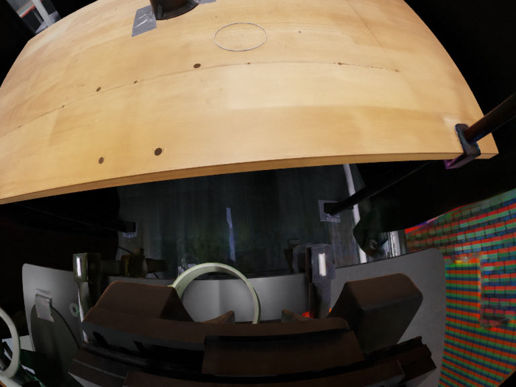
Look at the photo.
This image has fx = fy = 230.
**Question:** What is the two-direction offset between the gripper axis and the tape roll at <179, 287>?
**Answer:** left 7.2 cm, down 1.5 cm

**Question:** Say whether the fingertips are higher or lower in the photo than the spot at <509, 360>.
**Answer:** higher

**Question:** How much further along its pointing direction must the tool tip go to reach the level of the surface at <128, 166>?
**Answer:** 11.6 cm

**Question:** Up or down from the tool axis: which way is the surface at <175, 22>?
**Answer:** up

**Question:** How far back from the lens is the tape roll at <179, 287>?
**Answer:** 18.8 cm

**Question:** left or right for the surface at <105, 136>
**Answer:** left

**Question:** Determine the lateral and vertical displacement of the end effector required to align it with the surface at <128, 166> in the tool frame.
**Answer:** left 14.1 cm, up 8.3 cm

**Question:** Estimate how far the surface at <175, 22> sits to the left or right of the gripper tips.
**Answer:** left 13.5 cm

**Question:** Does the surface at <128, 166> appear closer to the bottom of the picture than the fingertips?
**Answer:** no

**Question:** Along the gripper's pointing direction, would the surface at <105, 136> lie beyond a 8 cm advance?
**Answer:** yes

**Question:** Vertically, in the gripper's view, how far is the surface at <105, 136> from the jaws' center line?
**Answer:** up 11.9 cm

